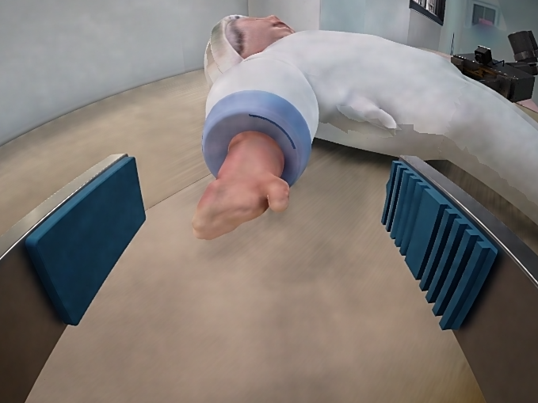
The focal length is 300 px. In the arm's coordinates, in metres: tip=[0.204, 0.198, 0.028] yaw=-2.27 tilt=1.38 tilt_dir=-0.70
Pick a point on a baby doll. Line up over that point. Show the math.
Baby doll: pixel (483, 134)
Going straight down, the gripper lands at: (263, 322)
Gap right in the image ≈ 0.140 m
Gap up in the image ≈ 0.080 m
Image right, in the arm's axes = (cos(yaw), sin(yaw)) = (cos(-2.27), sin(-2.27)) = (-0.644, -0.765)
Image up, in the arm's axes = (-sin(yaw), cos(yaw)) = (0.765, -0.644)
Move = gap right × image right + gap up × image up = 0.140 × (-0.644, -0.765) + 0.080 × (0.765, -0.644) = (-0.029, -0.159) m
Goal = tip + move = (0.204, 0.198) + (-0.029, -0.159) = (0.175, 0.039) m
Length of the move = √((-0.029)² + (-0.159)²) = 0.162 m
Lined up before moving (within 0.02 m)? 0.162 ≥ 0.02, so no
